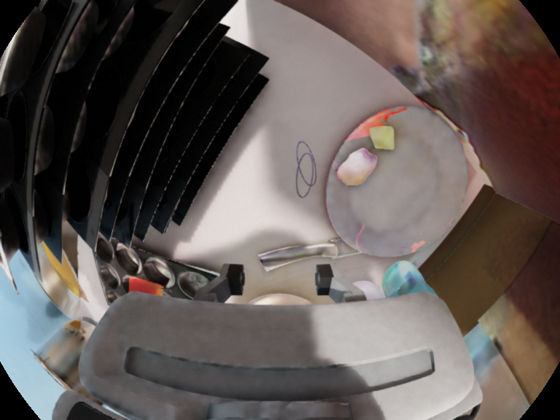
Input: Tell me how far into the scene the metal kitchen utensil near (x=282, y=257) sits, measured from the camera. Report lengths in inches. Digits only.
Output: 13.2
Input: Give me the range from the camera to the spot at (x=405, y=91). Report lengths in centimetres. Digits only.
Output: 24.9
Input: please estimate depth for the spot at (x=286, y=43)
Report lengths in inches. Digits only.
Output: 9.7
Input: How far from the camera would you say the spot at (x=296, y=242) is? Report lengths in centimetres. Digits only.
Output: 34.0
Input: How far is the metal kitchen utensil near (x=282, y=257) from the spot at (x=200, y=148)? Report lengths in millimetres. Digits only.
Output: 202
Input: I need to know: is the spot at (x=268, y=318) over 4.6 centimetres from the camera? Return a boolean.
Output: true
